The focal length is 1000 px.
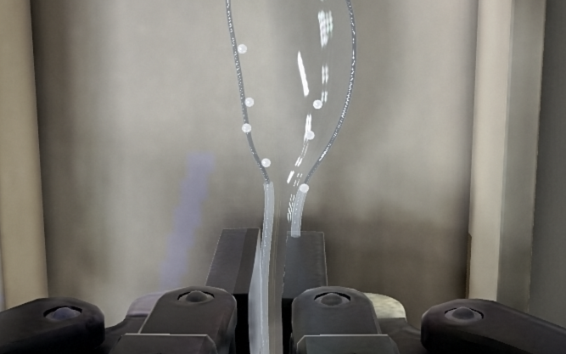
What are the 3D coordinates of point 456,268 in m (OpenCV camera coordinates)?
(0.035, 0.019, 0.200)

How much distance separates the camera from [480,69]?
0.187 metres

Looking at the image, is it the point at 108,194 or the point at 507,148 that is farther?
the point at 108,194

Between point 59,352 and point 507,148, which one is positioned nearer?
point 59,352

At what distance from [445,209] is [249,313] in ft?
0.191

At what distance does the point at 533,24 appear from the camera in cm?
16.4

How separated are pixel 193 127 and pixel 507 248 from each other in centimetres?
6.5

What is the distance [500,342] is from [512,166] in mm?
47

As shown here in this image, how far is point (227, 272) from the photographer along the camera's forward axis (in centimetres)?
16.4

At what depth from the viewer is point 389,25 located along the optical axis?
19.0cm

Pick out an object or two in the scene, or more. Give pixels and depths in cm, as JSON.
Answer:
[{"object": "clear plastic spoon", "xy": [293, 86], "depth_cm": 18.1}]

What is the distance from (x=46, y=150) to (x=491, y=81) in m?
0.086

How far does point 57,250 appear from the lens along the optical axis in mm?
200

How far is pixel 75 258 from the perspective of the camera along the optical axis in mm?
200

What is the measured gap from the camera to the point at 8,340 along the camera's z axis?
0.130 metres

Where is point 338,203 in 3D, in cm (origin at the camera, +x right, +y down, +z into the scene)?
(1.1, 0.5, 19.7)

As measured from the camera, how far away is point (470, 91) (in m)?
0.192

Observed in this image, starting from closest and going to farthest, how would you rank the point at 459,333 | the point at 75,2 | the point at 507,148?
the point at 459,333 → the point at 507,148 → the point at 75,2
